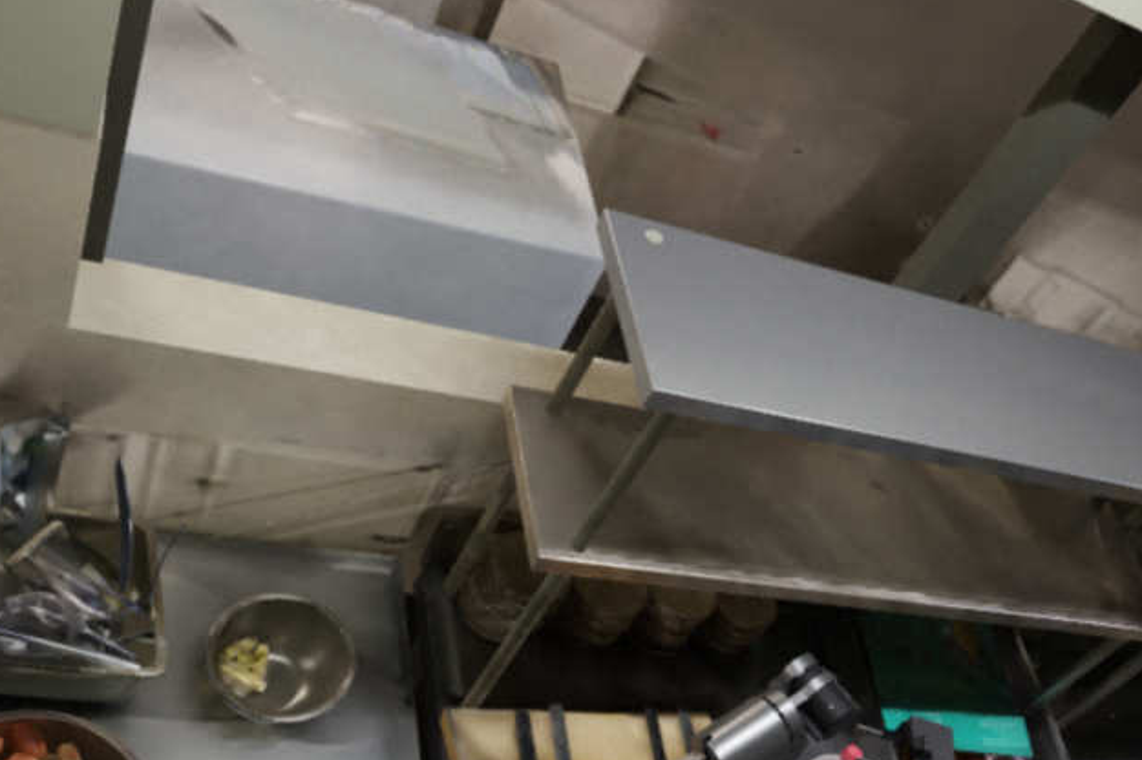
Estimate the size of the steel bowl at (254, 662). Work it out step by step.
Actual span ≈ 20.9 cm
Edge pixels: (204, 658), (356, 658)
Apparent span = 356 - 204 = 152 px
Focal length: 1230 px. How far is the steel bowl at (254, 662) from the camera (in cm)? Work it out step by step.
Distance = focal length × actual span / apparent span = 1230 × 20.9 / 152 = 169.1 cm
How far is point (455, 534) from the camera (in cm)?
200.9
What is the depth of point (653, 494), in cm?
176.6
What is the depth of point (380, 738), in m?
1.846
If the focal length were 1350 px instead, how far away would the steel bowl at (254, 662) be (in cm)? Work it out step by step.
Distance = focal length × actual span / apparent span = 1350 × 20.9 / 152 = 185.6 cm
